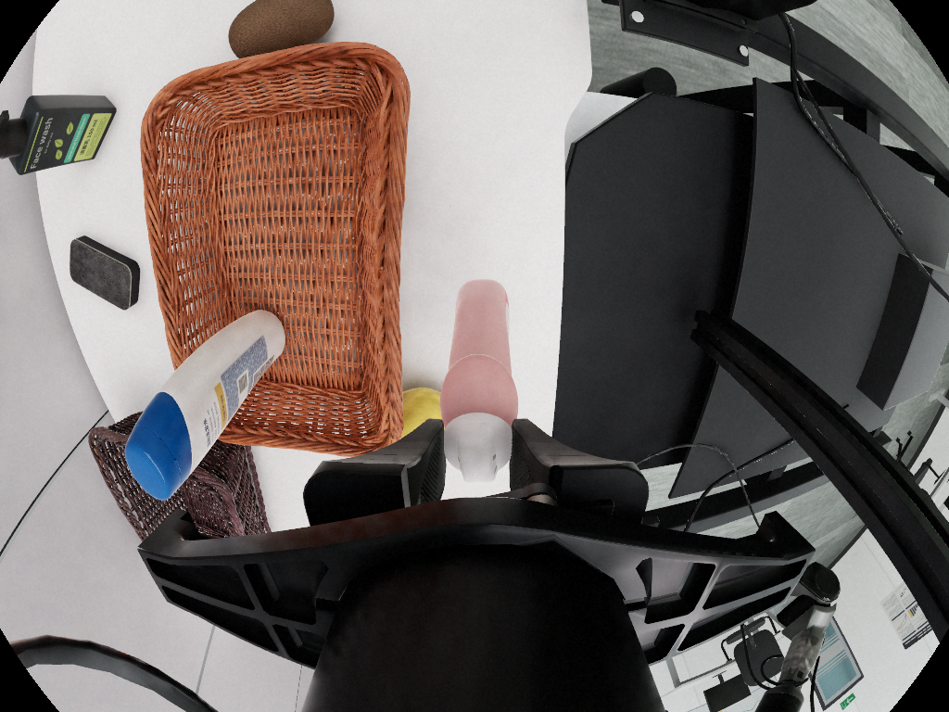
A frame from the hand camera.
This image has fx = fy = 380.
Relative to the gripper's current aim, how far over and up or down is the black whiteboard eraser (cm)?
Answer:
39.3 cm to the left / 10.5 cm up
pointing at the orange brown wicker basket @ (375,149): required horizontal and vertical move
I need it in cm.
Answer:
6.2 cm to the left / 14.5 cm up
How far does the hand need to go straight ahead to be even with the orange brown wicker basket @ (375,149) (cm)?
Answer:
approx. 9.2 cm
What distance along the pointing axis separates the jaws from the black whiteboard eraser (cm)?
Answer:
approx. 11.3 cm
